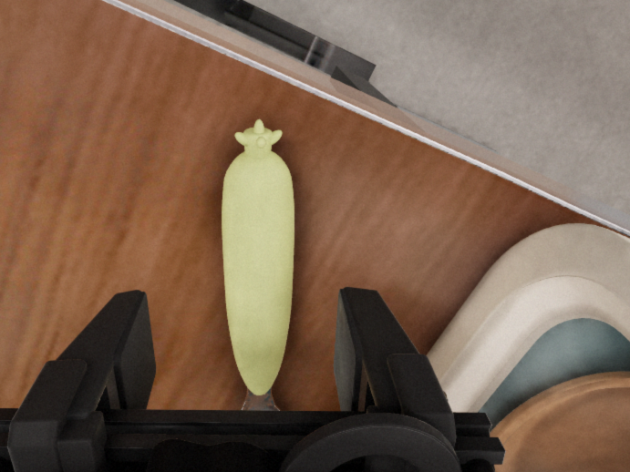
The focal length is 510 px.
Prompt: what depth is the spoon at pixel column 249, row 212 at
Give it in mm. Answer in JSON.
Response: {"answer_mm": 150}

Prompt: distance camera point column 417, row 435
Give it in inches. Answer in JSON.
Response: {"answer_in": 3.3}

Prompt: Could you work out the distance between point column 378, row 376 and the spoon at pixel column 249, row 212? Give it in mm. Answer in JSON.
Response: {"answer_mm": 67}

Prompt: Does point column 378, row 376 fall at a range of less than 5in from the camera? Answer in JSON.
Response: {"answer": true}

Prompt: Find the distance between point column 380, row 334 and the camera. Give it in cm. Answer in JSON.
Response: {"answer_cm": 11.4}

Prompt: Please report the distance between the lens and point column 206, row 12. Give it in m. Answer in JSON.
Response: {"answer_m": 0.753}

